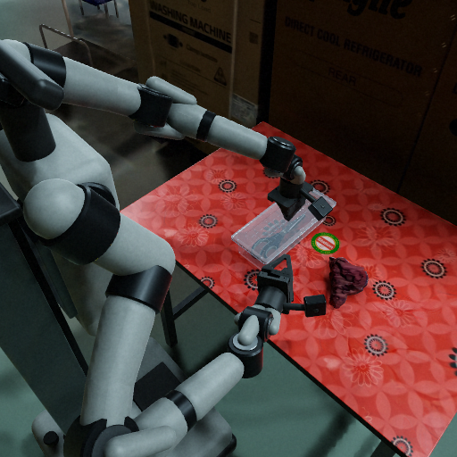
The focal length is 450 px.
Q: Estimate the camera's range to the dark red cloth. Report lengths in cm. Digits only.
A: 107.4
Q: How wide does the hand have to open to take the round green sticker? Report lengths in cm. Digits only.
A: 7.5
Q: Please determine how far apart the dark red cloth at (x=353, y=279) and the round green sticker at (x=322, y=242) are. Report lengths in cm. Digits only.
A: 15.6
